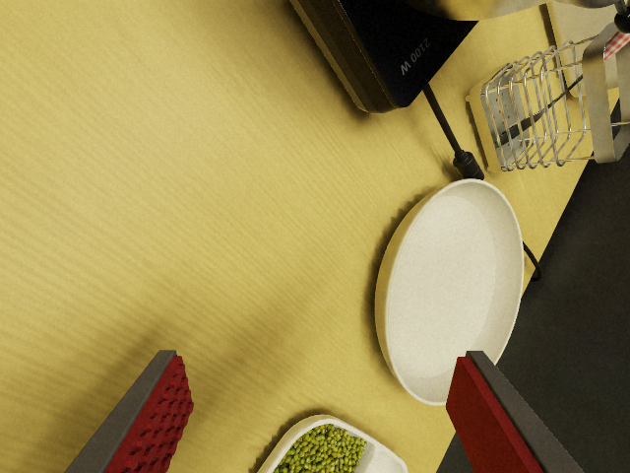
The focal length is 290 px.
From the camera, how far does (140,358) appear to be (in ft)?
0.536

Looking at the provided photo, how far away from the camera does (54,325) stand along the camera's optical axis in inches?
5.62

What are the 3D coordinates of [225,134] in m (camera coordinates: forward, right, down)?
(0.176, -0.054, -0.062)

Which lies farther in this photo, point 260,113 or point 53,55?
point 260,113

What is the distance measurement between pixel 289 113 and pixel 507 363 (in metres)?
0.446

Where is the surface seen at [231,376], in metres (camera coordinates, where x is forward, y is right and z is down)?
(0.192, -0.055, 0.094)

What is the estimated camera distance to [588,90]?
0.717ft

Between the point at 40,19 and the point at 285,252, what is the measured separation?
168mm

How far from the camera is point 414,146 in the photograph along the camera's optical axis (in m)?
0.261

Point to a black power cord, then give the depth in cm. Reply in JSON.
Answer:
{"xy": [466, 168], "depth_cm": 26.2}

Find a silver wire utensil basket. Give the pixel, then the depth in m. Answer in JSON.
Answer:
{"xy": [602, 128], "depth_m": 0.227}

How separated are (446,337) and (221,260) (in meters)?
0.252

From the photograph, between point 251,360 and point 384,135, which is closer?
point 251,360

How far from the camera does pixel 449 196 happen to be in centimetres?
27.9

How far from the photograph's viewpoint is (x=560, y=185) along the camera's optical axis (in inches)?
16.82

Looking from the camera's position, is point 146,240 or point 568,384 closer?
point 146,240

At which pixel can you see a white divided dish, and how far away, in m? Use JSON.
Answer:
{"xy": [382, 459], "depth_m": 0.270}

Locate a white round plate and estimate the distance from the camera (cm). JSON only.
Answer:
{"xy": [454, 238], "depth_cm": 29.8}

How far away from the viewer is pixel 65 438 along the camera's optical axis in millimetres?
149

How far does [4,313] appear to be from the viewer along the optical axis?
0.133 meters

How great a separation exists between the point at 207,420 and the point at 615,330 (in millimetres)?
473
